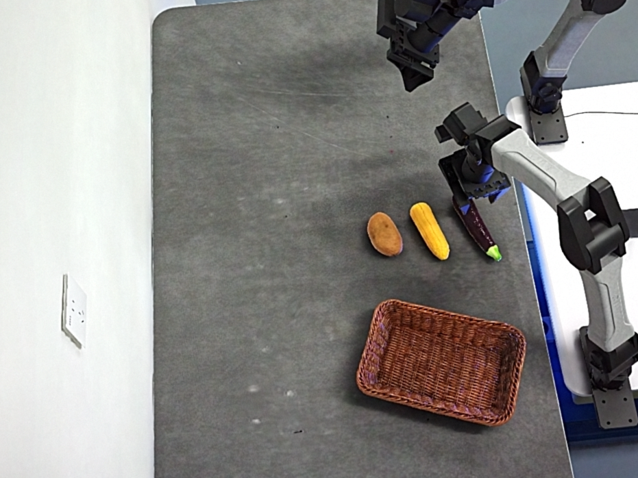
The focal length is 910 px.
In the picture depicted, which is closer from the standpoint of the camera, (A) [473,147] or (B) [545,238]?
(A) [473,147]

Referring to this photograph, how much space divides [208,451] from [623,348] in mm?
773

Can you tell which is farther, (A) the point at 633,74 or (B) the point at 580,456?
(A) the point at 633,74

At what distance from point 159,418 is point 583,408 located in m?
1.12

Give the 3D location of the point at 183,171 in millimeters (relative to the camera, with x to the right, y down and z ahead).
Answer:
(-291, -145, 1962)

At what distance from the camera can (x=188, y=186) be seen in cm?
194.5

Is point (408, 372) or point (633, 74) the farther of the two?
point (633, 74)

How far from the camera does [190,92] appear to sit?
2.05m

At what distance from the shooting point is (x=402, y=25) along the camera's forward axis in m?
1.70

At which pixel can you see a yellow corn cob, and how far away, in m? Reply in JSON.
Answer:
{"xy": [423, 215], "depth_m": 1.833}

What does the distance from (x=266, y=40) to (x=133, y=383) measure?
35.01 inches

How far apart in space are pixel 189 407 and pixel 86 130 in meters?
0.57

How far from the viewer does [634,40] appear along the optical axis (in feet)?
9.68

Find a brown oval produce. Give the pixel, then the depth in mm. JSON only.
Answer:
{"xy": [377, 231], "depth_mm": 1814}

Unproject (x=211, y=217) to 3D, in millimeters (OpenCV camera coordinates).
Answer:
(-225, -45, 1910)

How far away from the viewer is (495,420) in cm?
162.7

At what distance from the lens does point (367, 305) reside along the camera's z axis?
180.2 cm

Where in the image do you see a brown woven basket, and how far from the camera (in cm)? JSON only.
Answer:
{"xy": [507, 378], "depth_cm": 166.4}

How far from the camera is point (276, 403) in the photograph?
172.6 centimetres

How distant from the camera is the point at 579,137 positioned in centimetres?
193.0
